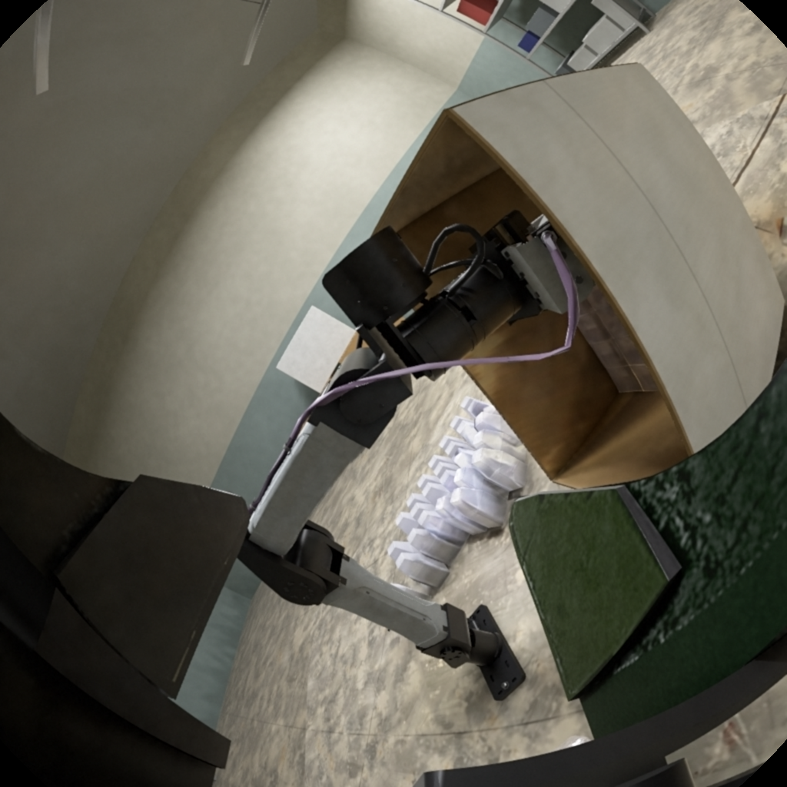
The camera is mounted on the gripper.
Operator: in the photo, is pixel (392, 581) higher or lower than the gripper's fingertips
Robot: lower
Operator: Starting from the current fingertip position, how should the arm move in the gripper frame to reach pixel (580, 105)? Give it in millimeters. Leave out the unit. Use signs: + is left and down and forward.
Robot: -149, -195, 176
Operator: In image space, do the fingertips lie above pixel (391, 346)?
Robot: no
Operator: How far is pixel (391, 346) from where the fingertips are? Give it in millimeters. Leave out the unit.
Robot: 203
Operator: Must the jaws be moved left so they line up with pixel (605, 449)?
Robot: no
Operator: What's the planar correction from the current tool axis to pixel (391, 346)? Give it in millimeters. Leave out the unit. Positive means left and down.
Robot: -5, 14
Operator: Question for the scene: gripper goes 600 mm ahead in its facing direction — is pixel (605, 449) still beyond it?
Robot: no
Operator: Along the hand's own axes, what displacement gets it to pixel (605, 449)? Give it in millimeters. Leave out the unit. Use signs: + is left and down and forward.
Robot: -289, 169, 271
